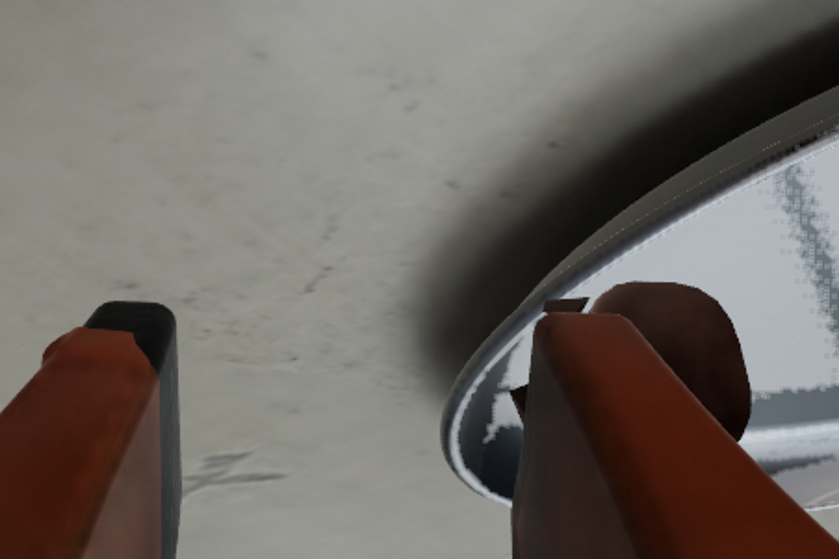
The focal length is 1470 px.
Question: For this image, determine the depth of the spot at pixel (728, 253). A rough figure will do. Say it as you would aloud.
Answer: Twenty-eight centimetres.

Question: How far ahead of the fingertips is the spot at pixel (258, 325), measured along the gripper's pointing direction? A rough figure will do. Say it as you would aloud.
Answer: Fourteen centimetres.

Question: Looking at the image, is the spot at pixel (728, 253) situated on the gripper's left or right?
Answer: Right.

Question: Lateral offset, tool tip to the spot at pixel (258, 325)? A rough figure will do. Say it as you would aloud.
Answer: Left two centimetres.

